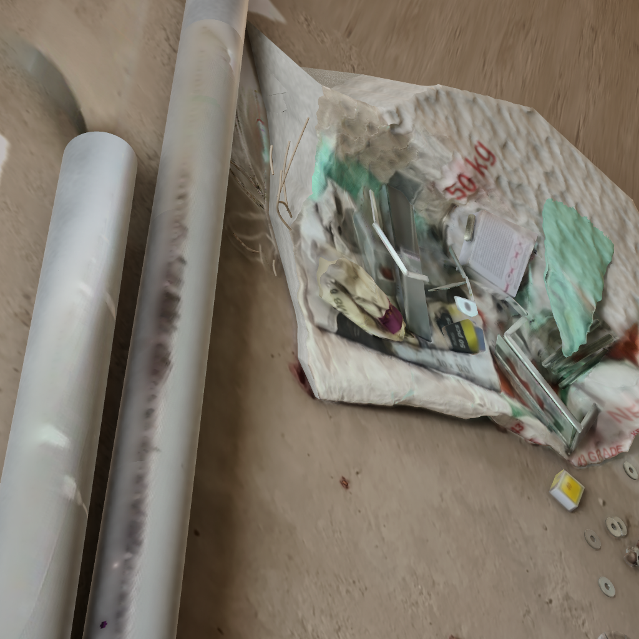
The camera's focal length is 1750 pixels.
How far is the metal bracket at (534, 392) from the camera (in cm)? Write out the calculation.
True span ≈ 15.0 cm
Endpoints: (496, 342), (570, 438)
Span in the image = √((570 − 496)² + (438 − 342)²) = 121 px
Distance from the camera = focal length × true span / span in the image = 1750 × 15.0 / 121 = 216.9 cm
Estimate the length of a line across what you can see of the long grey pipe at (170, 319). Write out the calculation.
True span ≈ 7.7 cm
Endpoints: (134, 314), (211, 326)
Span in the image = √((211 − 134)² + (326 − 314)²) = 78 px
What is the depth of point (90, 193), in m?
1.722
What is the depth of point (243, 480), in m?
1.742
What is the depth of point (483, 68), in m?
2.696
